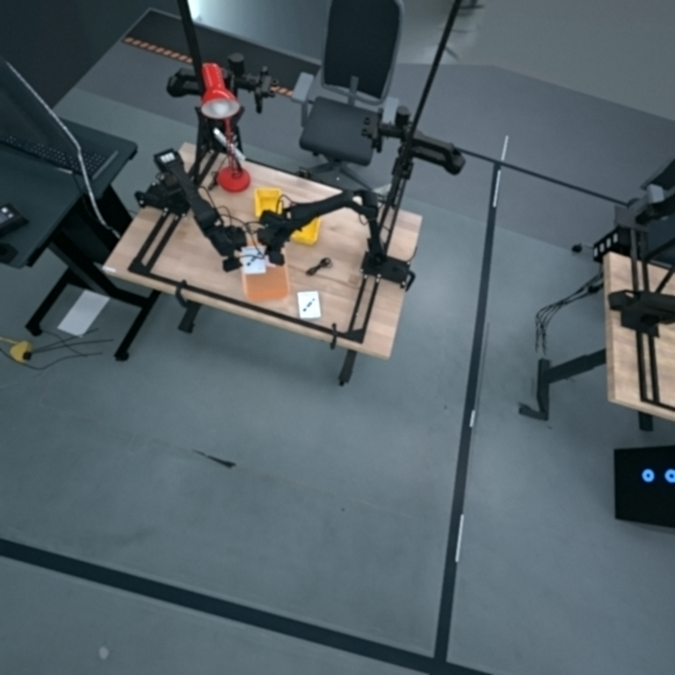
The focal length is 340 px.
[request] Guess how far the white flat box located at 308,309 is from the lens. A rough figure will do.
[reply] Measured from the camera, the white flat box located at 308,309 is 5 ft away.
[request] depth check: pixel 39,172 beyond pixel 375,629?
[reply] Nope.
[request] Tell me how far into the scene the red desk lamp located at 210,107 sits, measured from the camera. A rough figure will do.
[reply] From the viewpoint of this photo, the red desk lamp located at 210,107 is 4 ft away.
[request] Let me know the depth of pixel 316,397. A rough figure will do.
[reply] Measured from the camera, pixel 316,397 is 7 ft away.
